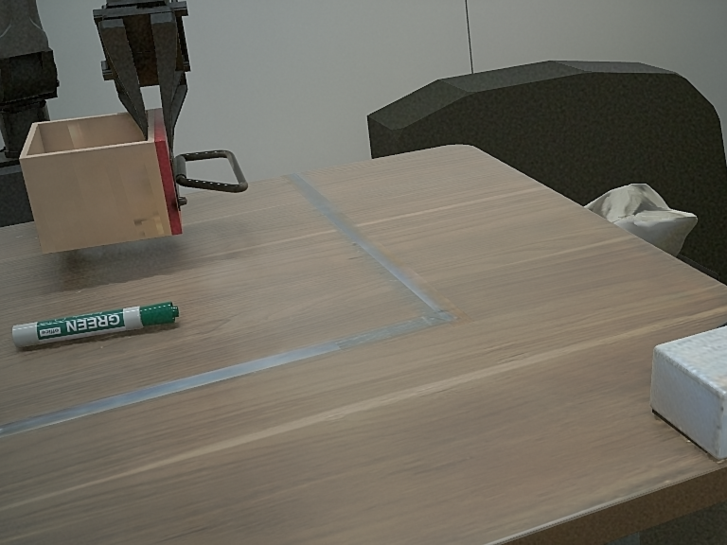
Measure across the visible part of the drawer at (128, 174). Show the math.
True size ≈ 19.6 cm
Edges: (26, 190), (236, 159)
Size in the image = √((236 − 26)² + (190 − 159)²) = 212 px
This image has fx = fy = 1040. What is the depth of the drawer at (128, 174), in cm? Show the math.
Distance from the camera = focal length × true size ÷ size in the image = 1040 × 19.6 ÷ 212 = 96.2 cm
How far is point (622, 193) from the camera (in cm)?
194.6
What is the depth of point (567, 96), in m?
2.160
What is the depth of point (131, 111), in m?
0.973
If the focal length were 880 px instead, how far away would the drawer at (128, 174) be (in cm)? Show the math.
Distance from the camera = focal length × true size ÷ size in the image = 880 × 19.6 ÷ 212 = 81.4 cm
